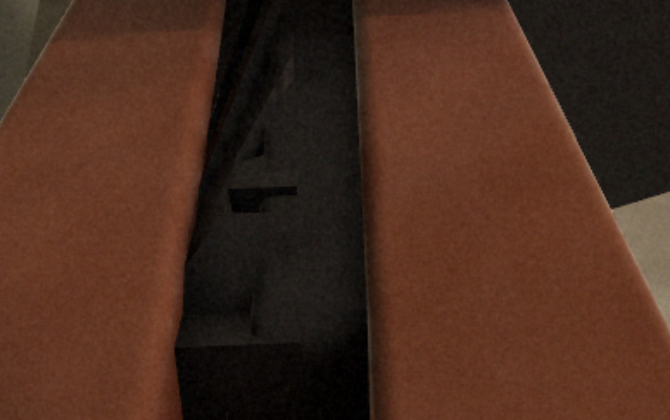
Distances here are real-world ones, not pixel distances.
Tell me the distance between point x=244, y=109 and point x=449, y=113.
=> approximately 7 mm
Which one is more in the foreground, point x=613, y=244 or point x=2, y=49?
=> point x=613, y=244
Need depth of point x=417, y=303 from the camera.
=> approximately 32 mm
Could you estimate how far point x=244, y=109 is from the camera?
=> approximately 43 mm
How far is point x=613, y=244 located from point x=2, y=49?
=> approximately 185 mm
